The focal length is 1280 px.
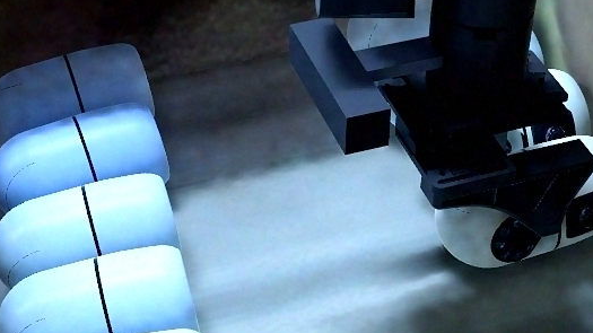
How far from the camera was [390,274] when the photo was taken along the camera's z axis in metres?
0.85

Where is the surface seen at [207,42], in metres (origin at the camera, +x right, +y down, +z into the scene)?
(-0.071, -0.099, 1.025)

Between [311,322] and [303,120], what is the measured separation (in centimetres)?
20.1

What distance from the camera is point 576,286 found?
822mm

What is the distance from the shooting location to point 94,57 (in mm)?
937

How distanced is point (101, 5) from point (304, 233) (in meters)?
0.25

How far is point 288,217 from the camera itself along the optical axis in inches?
35.35

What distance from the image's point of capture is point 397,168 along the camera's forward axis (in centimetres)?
91.9

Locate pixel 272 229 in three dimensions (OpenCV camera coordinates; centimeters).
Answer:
(-1.6, 4.4, 89.2)

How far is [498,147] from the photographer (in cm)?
72.3

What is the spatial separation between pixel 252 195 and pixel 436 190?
0.24 meters

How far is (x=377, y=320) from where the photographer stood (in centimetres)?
81.3

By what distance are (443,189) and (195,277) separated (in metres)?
0.23

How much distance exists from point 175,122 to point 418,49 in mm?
322

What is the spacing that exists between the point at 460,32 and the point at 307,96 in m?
0.32

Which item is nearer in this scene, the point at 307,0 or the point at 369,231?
the point at 369,231

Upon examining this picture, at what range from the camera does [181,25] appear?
1010 millimetres

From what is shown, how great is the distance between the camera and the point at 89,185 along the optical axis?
0.84 meters

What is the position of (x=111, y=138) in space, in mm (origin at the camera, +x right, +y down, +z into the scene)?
(-125, -19, 874)
